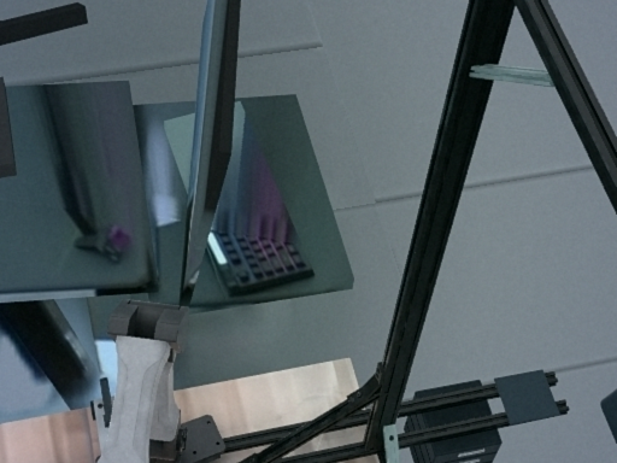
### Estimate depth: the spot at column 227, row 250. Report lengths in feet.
6.7 ft

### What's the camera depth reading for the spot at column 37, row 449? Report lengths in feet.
6.2 ft

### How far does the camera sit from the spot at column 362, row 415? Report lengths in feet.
6.4 ft

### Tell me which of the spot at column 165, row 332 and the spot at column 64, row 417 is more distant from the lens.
the spot at column 64, row 417

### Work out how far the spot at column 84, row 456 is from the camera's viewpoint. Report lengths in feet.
6.2 ft

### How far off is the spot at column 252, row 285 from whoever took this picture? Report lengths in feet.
6.5 ft

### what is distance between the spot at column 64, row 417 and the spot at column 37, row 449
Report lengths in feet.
0.2 ft

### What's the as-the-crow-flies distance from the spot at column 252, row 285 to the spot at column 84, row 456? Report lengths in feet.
1.3 ft

